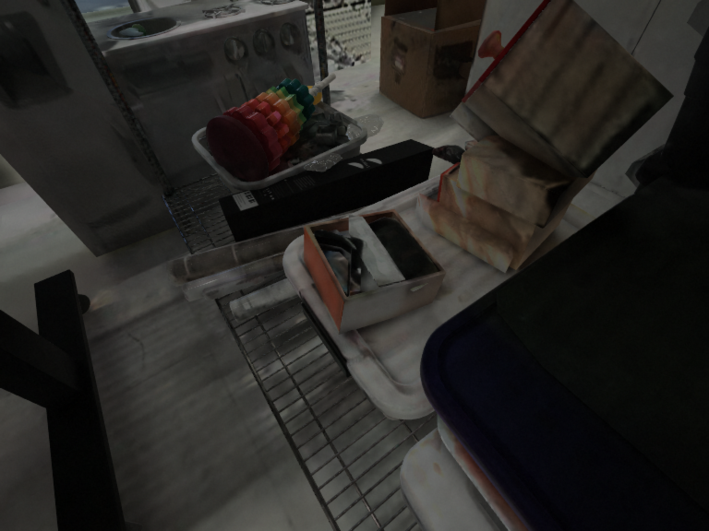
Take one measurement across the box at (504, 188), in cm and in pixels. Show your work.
Actual size ≈ 15.0 cm
Edges: (480, 258), (519, 147)
Size in pixels = sqrt((519 - 480)^2 + (258 - 147)^2) = 118 px
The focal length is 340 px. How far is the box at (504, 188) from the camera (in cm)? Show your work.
Distance = focal length * actual size / size in pixels = 340 * 15.0 / 118 = 43.2 cm
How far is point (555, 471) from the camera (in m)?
0.248
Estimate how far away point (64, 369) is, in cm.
56.9
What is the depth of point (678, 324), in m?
0.310
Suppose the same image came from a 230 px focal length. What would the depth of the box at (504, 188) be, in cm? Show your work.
Distance = focal length * actual size / size in pixels = 230 * 15.0 / 118 = 29.2 cm
